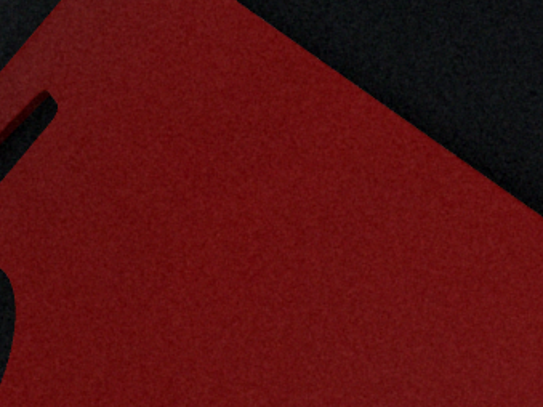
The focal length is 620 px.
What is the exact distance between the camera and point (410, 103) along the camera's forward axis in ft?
0.285

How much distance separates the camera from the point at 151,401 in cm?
8.5

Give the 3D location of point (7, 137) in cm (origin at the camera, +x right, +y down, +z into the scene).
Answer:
(-6.7, -1.6, 14.5)

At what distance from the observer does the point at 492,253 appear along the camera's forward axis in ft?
0.231

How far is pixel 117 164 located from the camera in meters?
0.110

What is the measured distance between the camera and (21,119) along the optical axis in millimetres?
144

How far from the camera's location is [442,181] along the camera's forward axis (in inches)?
3.00

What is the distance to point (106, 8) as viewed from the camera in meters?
0.139

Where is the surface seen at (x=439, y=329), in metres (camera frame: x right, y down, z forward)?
(0.015, 0.012, 0.070)

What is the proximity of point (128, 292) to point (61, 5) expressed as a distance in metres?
0.095

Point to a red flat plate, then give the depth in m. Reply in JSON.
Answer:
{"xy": [415, 351], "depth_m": 0.070}

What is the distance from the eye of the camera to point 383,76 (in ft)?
0.299
